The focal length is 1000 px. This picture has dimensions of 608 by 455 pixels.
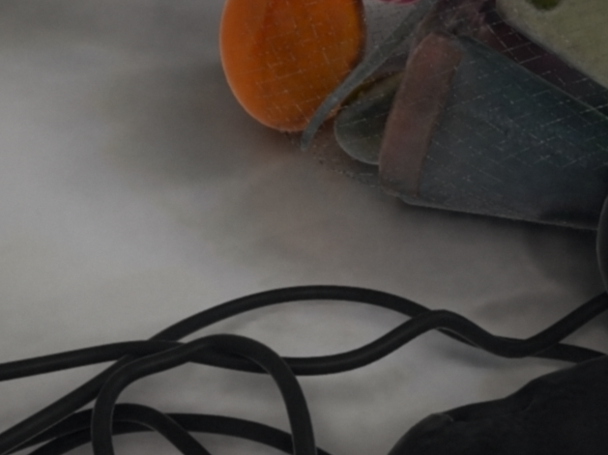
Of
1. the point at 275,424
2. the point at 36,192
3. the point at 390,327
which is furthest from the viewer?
the point at 36,192

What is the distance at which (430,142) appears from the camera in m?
0.271

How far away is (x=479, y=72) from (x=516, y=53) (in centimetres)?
4.9

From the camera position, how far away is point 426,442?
15.8 cm

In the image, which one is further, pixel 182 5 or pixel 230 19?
pixel 182 5

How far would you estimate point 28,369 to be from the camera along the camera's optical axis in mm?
218

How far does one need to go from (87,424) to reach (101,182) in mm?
137

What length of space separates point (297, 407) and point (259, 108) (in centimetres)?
16.3

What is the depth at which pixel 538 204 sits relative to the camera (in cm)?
26.5

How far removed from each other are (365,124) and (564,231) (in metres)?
0.067

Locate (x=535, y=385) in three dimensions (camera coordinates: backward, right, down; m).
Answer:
(-0.166, 0.037, 0.026)

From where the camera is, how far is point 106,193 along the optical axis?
1.091ft

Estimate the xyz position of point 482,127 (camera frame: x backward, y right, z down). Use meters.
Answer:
(-0.264, 0.047, -0.027)

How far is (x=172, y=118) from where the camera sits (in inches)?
14.76

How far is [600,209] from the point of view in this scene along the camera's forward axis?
0.257m

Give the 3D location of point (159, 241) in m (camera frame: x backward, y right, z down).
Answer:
(-0.303, -0.044, 0.004)

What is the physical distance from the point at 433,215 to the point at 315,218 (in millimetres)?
35

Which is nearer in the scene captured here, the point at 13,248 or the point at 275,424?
the point at 275,424

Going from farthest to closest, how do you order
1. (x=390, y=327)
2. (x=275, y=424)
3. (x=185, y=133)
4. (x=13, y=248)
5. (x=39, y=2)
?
1. (x=39, y=2)
2. (x=185, y=133)
3. (x=13, y=248)
4. (x=390, y=327)
5. (x=275, y=424)

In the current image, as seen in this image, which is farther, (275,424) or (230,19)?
(230,19)

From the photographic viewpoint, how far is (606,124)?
10.18 inches

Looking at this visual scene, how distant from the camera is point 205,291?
0.278m

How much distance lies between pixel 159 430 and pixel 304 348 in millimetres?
53
